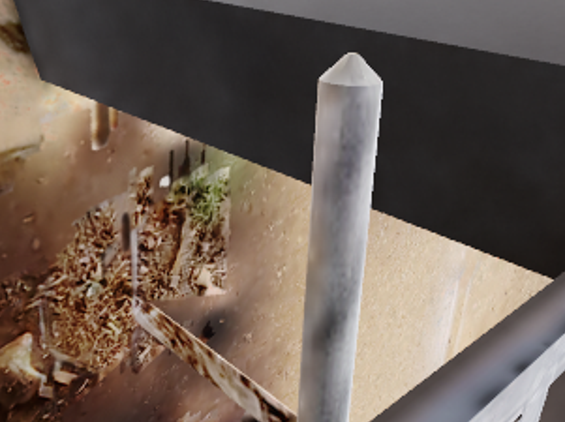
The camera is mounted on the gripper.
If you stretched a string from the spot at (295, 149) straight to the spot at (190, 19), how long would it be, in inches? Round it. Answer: ~5 in
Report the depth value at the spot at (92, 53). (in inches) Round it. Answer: ~27 in
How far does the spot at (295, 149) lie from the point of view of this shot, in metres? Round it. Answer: ~0.54 m
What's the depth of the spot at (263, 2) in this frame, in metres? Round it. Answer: ~0.50 m
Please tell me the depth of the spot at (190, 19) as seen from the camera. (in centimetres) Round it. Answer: ~55 cm
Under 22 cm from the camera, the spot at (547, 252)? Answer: no
